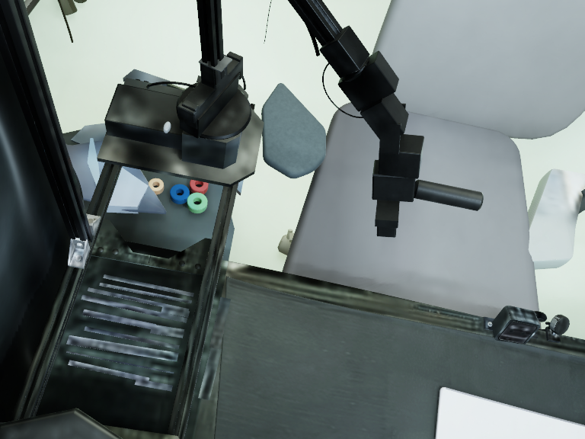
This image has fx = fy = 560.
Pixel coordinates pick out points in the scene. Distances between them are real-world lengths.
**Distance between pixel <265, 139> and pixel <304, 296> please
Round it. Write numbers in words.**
Seventeen inches.

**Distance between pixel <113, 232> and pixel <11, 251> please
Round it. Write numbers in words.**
Seven inches.

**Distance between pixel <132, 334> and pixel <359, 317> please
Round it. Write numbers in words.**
Twelve inches.

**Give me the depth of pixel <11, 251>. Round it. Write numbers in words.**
Twenty-three inches.

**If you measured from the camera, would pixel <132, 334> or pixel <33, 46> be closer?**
Pixel <33, 46>.

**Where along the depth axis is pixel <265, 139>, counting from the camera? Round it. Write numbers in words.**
Forty-three inches.

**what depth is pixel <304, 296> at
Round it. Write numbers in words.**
Thirty inches.

